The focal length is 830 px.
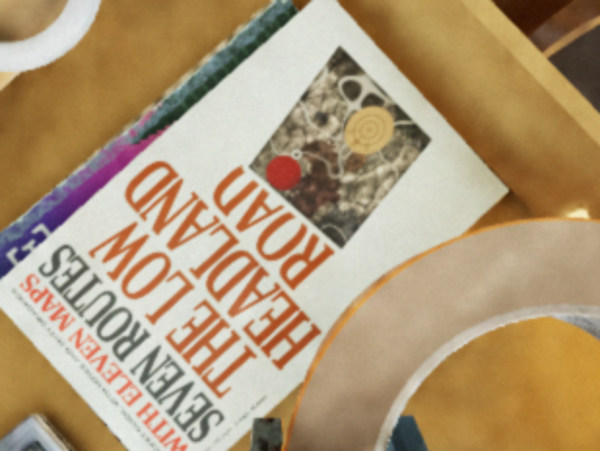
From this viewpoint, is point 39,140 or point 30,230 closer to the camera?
point 30,230

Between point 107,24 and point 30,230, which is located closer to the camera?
point 30,230

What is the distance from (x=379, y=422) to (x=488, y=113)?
7.22 inches

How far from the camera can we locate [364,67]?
0.33 metres

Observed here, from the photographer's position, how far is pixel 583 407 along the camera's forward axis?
356 millimetres

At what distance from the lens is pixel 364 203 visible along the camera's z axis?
321mm

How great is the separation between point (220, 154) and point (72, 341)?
0.299 feet

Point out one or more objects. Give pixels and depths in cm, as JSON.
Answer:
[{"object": "white paperback book", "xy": [200, 278], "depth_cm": 32.0}]

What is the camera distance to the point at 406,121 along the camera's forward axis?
12.78 inches

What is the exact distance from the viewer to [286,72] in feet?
1.07

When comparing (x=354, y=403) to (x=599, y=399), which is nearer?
(x=354, y=403)

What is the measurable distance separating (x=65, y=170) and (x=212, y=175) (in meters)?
0.09

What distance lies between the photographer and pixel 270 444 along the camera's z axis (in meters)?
0.18

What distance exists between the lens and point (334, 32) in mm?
328

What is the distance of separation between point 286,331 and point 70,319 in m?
0.08

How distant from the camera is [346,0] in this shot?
361 mm

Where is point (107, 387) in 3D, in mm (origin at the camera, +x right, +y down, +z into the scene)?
(-73, 62, 317)

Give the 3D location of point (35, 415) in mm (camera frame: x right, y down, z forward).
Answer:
(-111, 80, 348)
